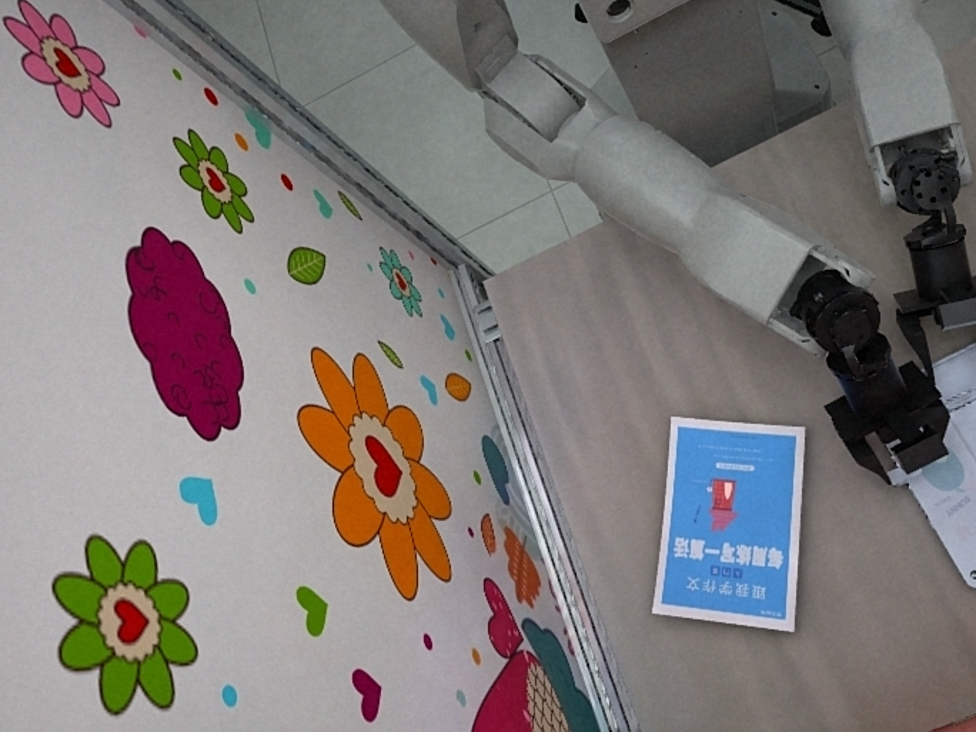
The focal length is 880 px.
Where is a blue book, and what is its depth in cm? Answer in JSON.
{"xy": [729, 544], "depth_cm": 99.9}
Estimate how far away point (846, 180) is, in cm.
110.6
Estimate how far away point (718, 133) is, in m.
1.24
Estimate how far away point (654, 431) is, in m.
1.08
